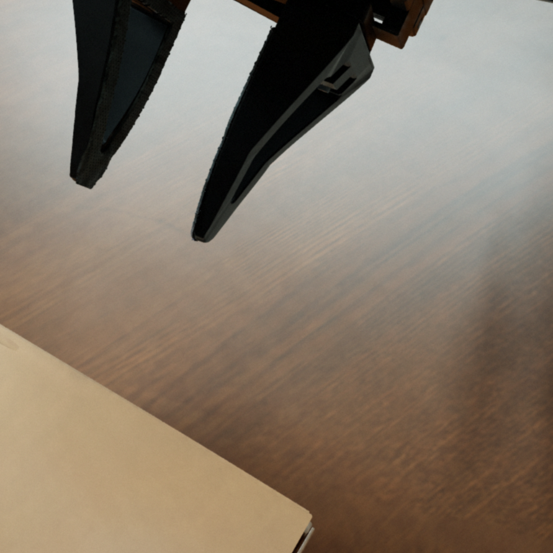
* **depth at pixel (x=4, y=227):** 0.473 m.
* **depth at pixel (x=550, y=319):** 0.488 m.
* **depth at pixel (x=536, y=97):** 0.559 m.
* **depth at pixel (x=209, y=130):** 0.518 m.
